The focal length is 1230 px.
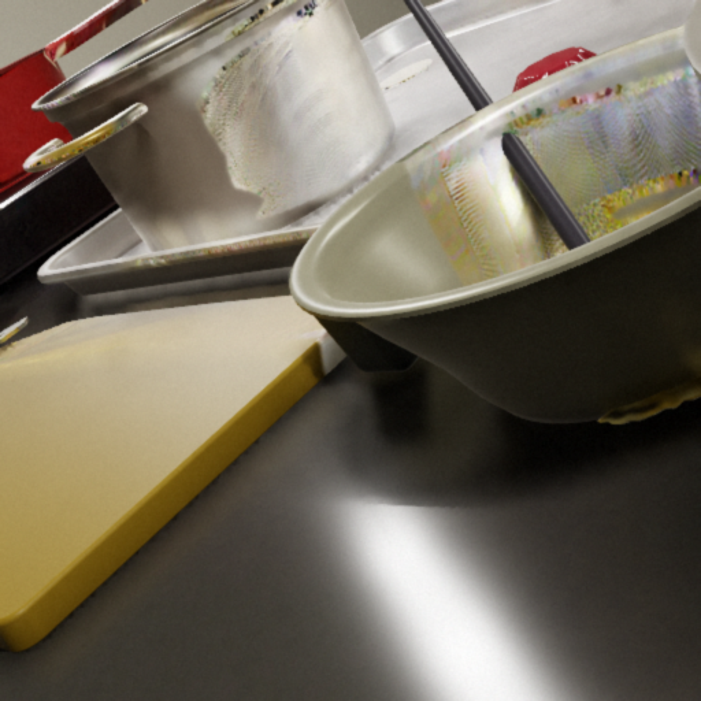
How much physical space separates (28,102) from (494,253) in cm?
65.5

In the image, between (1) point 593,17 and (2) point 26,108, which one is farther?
(2) point 26,108

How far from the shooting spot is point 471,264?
419 mm

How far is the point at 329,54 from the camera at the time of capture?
68.0 cm

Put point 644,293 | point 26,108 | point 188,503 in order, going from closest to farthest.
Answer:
point 644,293
point 188,503
point 26,108

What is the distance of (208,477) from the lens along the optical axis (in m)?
0.44

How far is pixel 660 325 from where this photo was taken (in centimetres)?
31.1

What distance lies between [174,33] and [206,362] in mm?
371

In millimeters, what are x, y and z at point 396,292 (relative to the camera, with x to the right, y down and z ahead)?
(15, -19, 397)

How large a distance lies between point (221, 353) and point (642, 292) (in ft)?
0.83

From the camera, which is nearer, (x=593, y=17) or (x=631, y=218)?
(x=631, y=218)

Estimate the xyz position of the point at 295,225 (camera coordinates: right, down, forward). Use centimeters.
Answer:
(-3.1, -7.0, 68.9)

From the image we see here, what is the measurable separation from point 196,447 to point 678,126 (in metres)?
0.20

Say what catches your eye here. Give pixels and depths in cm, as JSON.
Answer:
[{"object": "steel pot", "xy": [141, 114], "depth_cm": 64.5}, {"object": "dark utensil", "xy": [556, 204], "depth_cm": 40.0}]

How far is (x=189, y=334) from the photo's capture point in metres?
0.56

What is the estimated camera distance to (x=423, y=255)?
415 millimetres

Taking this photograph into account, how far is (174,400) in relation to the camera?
493 mm

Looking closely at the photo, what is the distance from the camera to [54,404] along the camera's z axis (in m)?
0.57
